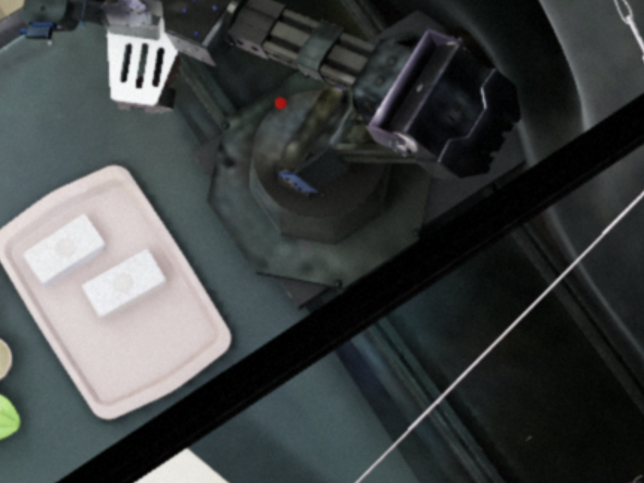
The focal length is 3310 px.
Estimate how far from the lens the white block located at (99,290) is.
312 cm.
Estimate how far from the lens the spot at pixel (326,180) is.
298 cm.
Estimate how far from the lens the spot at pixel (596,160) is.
181 cm.
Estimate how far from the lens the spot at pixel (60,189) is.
316 cm.
